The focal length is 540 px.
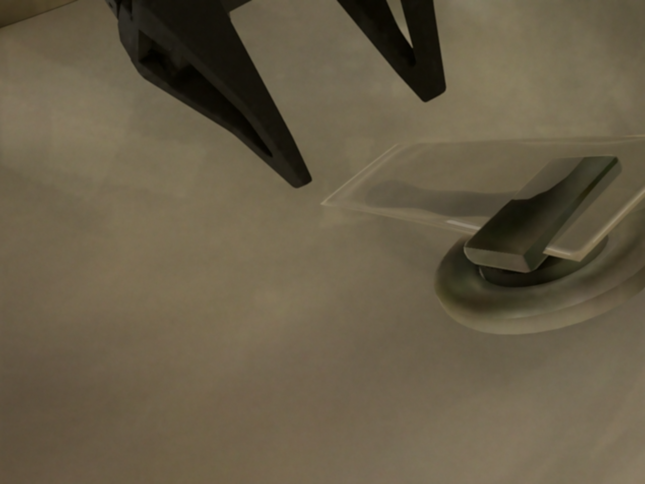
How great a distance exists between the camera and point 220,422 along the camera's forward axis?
0.463 ft

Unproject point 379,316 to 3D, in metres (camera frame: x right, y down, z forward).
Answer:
(0.017, 0.023, 0.167)

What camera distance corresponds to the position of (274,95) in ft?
1.064

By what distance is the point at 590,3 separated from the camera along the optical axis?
7.99 inches

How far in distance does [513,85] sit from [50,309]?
0.213 meters

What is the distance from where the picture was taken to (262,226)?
251 mm

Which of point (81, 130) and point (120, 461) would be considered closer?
point (120, 461)

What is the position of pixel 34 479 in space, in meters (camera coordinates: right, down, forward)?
(-0.069, 0.057, 0.130)

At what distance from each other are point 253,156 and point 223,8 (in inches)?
5.53

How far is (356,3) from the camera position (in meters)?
0.224

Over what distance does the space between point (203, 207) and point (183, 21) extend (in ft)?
0.414

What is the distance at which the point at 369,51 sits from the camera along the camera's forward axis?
31.0 centimetres

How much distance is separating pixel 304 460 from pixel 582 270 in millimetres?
82

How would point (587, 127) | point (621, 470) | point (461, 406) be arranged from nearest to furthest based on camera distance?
point (621, 470)
point (461, 406)
point (587, 127)

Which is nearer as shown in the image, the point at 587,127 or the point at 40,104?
the point at 587,127

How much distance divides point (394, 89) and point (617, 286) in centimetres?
19.3

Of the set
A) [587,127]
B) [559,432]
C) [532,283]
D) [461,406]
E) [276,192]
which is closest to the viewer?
[559,432]

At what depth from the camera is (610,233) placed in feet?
0.473

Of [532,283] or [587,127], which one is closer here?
[532,283]

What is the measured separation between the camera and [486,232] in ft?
0.466

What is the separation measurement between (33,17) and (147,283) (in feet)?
0.679

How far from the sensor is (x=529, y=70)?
0.233 metres

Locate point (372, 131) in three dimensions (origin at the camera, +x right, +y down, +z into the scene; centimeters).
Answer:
(2.6, -5.7, 28.4)
